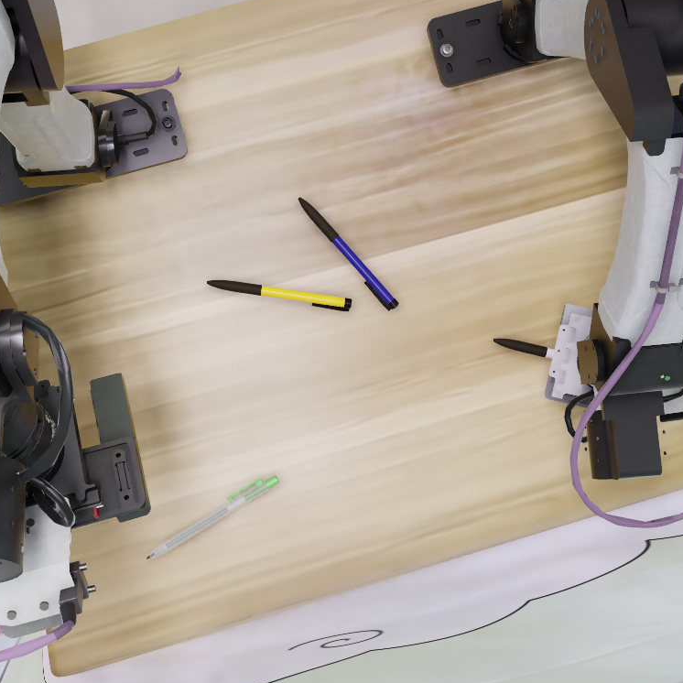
From where this photo was taken, how far away is the clear pen @ (238, 503) (centimetres)?
Answer: It's 112.9 cm away.
From where this photo was taken, how far away is the yellow pen @ (330, 300) (centimetres)?
Answer: It's 113.5 cm away.
From where this photo was taken, how far away is the blue pen @ (381, 296) (centimetres)?
Answer: It's 114.1 cm away.
From where this photo was taken, how far away is the white pen @ (550, 352) (centimetres)?
Answer: It's 114.9 cm away.
From where this photo was taken, how far away is the spot at (265, 388) (centimetres)?
Answer: It's 114.2 cm away.
From where this photo was taken, how far away is the spot at (215, 190) (centimetres)?
Answer: It's 113.9 cm away.
